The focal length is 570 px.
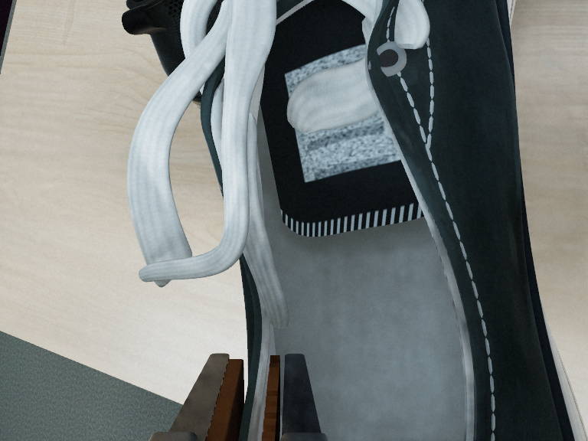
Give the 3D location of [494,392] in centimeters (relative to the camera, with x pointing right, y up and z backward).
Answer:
(3.1, -2.7, -8.8)

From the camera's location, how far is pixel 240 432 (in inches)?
4.21

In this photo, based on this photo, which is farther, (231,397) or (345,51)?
(345,51)

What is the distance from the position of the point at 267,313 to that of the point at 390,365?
34mm

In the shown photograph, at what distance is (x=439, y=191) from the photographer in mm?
88

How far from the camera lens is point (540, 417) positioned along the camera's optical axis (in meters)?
0.095

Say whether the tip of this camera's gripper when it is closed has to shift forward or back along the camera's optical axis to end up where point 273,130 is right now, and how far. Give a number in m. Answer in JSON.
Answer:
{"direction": "forward", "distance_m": 0.020}

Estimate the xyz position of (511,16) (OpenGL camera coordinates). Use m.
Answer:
(0.057, 0.053, -0.148)

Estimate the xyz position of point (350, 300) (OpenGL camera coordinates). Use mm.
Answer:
(13, -19, -136)

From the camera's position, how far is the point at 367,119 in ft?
0.401

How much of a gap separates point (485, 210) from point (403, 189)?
0.086 feet

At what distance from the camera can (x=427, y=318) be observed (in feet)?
0.412

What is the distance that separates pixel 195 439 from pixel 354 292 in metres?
0.065

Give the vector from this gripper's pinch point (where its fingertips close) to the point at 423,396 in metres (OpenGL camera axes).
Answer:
(0.036, -0.002, -0.004)

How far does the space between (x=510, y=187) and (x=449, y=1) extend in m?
0.038

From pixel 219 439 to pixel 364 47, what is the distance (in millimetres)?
82

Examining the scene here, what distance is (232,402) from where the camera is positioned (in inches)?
3.89

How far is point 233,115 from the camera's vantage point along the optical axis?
0.271 ft

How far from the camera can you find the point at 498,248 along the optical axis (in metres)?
0.099

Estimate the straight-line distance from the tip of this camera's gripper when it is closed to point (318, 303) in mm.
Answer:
29

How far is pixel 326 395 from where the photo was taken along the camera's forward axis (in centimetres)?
13.5

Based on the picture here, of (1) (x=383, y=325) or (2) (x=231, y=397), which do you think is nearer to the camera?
(2) (x=231, y=397)

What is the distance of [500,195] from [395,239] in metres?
0.034

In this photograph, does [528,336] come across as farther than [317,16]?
No

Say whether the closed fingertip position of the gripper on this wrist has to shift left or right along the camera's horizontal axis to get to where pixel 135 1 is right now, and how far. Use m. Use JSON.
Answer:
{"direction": "left", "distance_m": 0.082}
